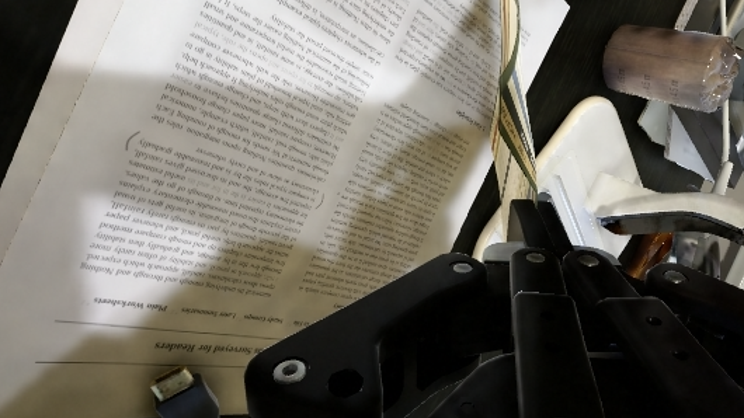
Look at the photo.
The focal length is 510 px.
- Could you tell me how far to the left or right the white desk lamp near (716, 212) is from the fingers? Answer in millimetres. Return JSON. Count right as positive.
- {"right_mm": 153}
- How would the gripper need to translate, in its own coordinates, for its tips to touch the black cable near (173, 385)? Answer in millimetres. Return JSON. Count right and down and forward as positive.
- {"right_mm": -143, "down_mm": 85, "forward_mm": 19}
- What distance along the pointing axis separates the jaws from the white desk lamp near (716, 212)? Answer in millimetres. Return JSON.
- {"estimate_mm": 157}
